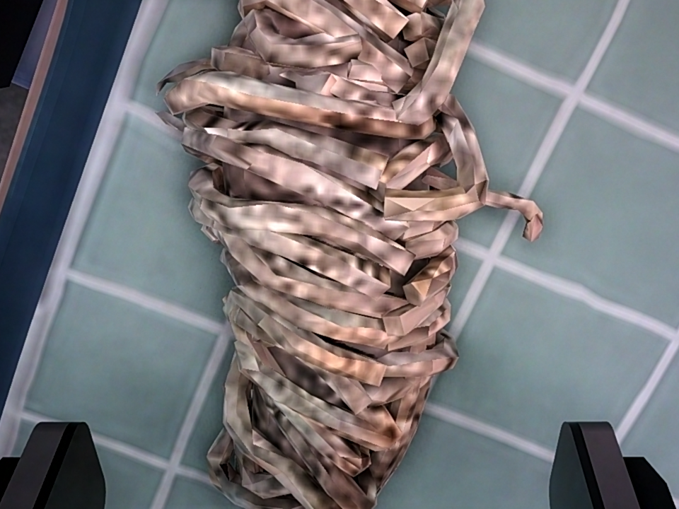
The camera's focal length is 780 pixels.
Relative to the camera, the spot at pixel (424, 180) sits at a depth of 5.6 inches.
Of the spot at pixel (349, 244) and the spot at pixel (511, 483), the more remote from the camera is the spot at pixel (511, 483).
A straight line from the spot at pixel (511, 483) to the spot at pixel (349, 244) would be 3.6 inches long.
